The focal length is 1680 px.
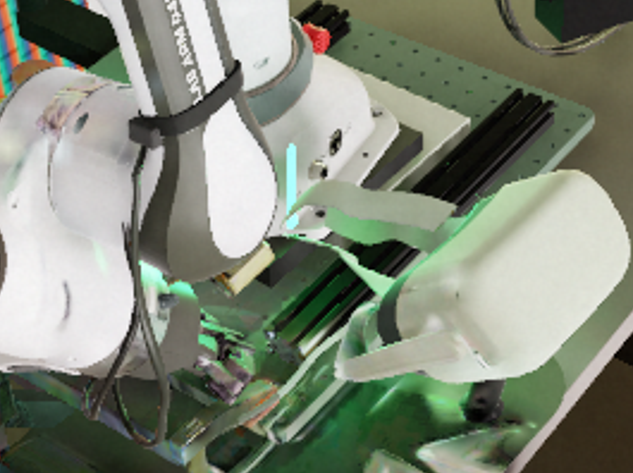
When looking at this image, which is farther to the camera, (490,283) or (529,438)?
(529,438)

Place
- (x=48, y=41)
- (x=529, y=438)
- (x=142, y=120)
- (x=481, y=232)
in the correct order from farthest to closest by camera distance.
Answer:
(x=48, y=41)
(x=529, y=438)
(x=481, y=232)
(x=142, y=120)

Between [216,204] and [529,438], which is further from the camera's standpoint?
[529,438]

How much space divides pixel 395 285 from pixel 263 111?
19.9 centimetres

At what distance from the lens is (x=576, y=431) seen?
2048 millimetres

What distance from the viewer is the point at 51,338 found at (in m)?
0.995

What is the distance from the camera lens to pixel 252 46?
1217 mm

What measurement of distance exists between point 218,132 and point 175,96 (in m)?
0.041

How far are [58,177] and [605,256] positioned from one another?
37.4cm

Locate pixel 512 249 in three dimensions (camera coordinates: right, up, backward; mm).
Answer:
(125, -8, -1074)

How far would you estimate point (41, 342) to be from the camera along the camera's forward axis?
994 millimetres

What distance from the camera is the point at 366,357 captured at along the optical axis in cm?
112.9

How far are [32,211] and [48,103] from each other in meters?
0.067

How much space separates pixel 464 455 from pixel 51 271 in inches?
14.95

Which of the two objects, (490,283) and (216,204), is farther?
(490,283)

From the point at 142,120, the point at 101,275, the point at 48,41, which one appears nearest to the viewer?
the point at 142,120

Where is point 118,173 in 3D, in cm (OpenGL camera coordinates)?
(-11.4, 3.6, -95.8)

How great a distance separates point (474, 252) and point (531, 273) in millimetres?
39

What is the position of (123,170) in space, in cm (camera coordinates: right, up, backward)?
(-11.1, 3.8, -95.6)

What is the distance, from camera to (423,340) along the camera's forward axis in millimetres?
1088

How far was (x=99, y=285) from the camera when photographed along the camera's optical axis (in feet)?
3.325

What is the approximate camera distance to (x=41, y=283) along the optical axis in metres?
0.965

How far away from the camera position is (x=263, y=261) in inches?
42.94
